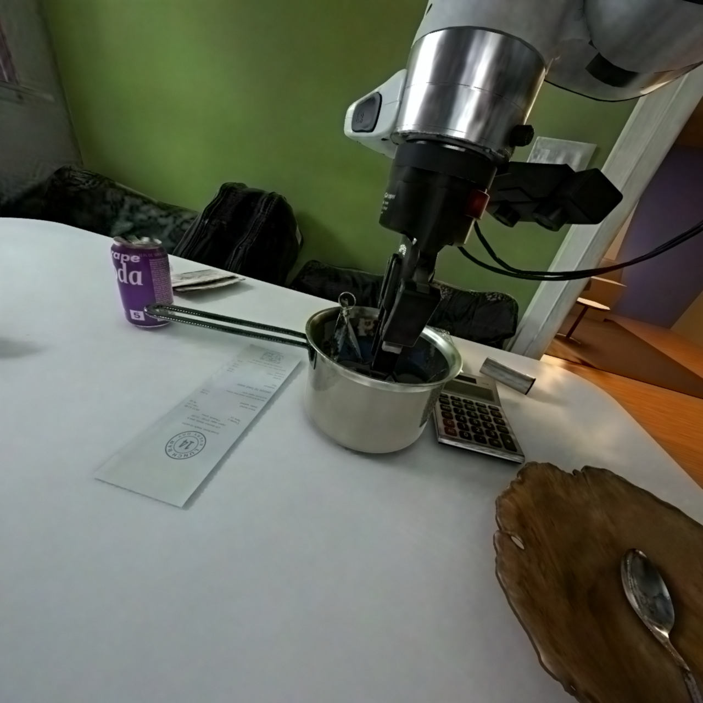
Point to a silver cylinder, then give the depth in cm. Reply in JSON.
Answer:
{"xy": [511, 377], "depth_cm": 46.2}

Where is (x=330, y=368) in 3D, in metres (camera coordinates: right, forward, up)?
(-0.020, 0.258, -0.016)

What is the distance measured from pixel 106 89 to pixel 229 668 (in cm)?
198.3

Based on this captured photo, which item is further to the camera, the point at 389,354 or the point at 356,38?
the point at 356,38

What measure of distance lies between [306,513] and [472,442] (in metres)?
0.20

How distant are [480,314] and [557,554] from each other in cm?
84.1

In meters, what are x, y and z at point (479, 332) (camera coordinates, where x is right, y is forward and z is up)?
(0.446, 0.952, 0.068)

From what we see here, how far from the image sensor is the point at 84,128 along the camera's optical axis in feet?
4.33

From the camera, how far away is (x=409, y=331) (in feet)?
0.70

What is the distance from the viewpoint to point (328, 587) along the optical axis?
0.19 m

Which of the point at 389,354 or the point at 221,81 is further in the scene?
the point at 221,81

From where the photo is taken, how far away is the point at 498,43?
0.474 feet

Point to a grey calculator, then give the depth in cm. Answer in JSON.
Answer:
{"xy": [469, 430], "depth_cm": 33.9}

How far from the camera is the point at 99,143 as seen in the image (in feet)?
4.36

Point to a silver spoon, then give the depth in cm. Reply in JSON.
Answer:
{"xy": [639, 573], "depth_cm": 21.9}

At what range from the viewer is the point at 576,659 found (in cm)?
14.8

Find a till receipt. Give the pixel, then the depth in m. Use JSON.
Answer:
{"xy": [236, 391], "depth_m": 0.335}

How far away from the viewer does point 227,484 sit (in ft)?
0.78

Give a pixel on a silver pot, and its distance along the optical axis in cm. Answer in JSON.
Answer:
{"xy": [339, 399], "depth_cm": 26.4}

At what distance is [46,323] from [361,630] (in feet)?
1.72

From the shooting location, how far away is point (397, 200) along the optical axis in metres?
0.20

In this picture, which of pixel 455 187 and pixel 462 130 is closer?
pixel 462 130

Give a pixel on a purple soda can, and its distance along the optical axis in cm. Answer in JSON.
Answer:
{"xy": [131, 261], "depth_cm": 36.5}
